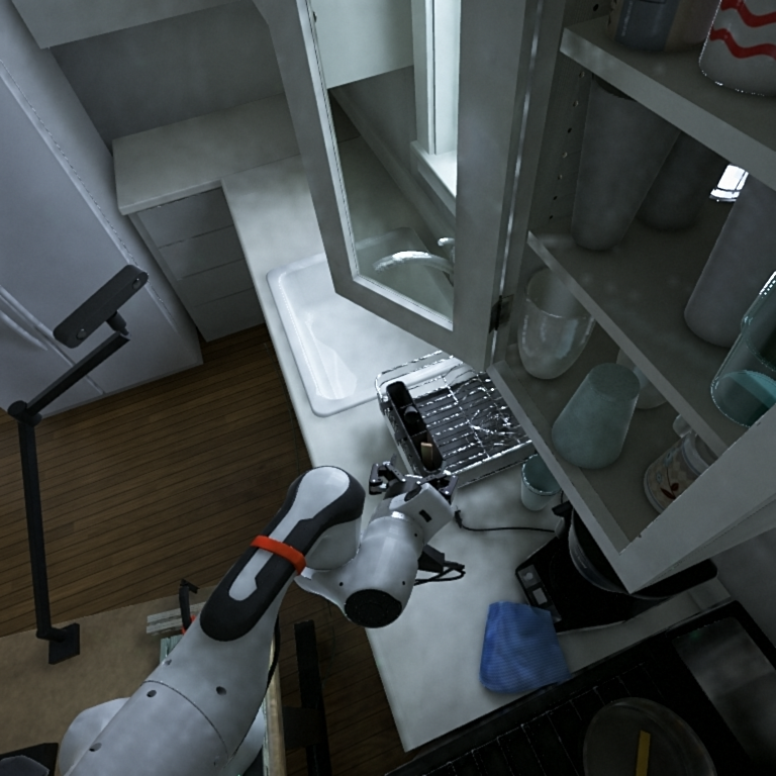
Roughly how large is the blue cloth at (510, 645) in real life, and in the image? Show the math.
Physical span ≈ 14.8 cm
Endpoints: (482, 653), (556, 634)
Span in the image = √((556 − 482)² + (653 − 634)²) = 76 px
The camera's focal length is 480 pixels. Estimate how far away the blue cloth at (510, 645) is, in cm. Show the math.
Depth = focal length × physical span ÷ span in the image = 480 × 14.8 ÷ 76 = 93.5 cm
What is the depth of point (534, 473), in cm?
108.2
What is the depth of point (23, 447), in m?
0.97
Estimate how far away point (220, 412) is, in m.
2.45
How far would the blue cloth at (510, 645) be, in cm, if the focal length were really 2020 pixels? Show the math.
Depth = focal length × physical span ÷ span in the image = 2020 × 14.8 ÷ 76 = 393.4 cm
